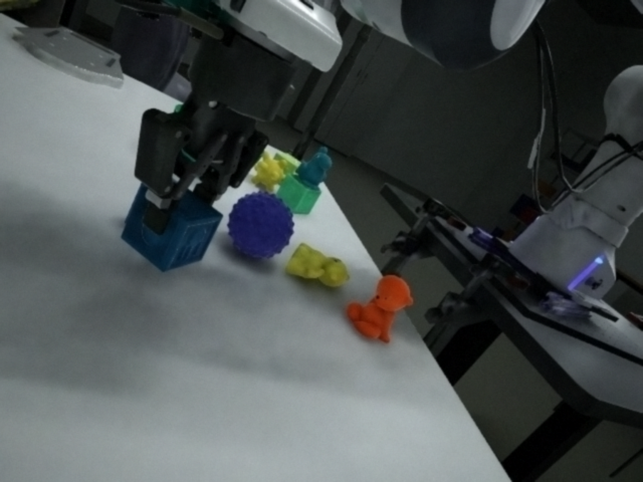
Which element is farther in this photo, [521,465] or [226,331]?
[521,465]

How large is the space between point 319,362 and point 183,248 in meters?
0.18

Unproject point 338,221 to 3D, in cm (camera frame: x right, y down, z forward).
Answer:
(3.5, -4.1, 88.3)

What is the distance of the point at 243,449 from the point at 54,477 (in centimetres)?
11.8

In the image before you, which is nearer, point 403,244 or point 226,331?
point 226,331

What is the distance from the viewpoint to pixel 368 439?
0.38 metres

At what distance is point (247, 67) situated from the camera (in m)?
0.30

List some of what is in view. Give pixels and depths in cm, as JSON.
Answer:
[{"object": "teal toy animal", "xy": [313, 172], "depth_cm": 76.0}, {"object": "purple ball", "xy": [269, 223], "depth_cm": 50.4}, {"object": "red toy", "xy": [379, 308], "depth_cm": 54.6}, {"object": "dark blue block", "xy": [161, 252], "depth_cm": 36.1}, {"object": "yellow toy", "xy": [332, 268], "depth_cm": 57.7}]

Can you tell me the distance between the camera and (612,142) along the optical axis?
0.69 metres

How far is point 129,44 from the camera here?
175.0 centimetres

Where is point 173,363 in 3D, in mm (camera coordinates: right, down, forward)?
(-117, 96, 335)

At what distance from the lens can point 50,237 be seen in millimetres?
381

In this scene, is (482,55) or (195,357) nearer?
(482,55)

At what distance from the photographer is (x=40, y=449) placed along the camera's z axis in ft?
0.77

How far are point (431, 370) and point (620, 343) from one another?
0.46m

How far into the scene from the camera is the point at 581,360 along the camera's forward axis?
1.887 feet

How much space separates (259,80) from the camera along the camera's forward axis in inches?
12.00

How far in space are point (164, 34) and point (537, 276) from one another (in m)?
1.66
